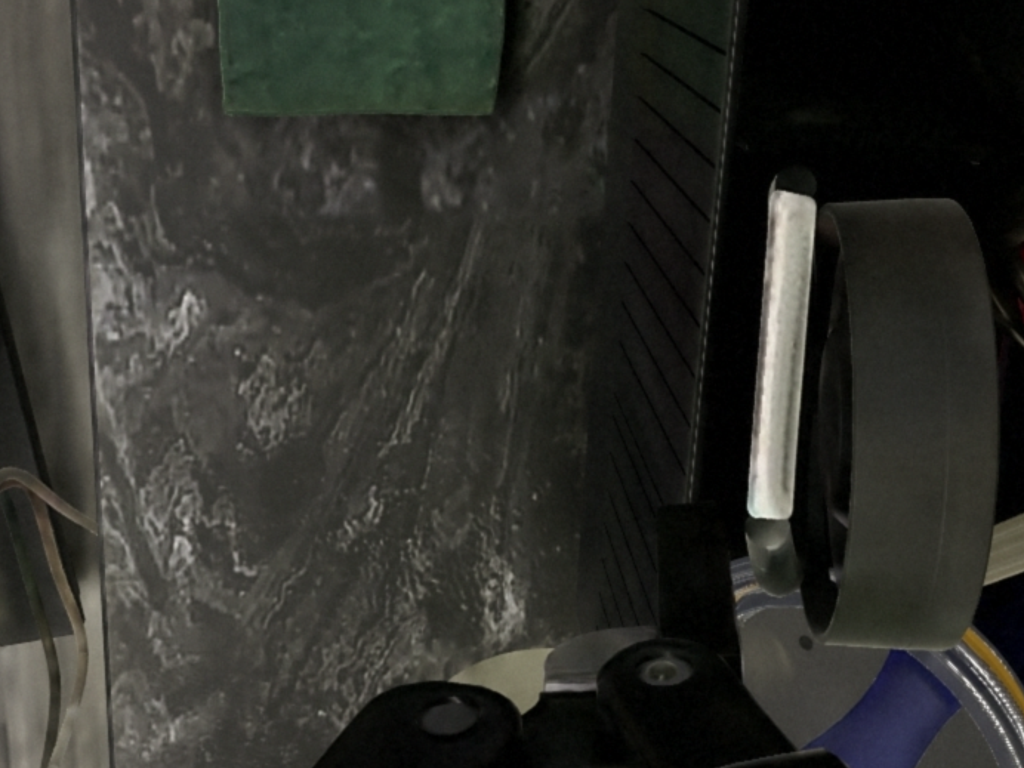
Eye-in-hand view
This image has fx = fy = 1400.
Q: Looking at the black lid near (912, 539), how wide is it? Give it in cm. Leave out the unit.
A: 3.7
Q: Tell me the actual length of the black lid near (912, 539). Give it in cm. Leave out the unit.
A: 7.4
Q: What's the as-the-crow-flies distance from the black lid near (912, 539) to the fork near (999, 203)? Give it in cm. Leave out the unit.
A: 7.2
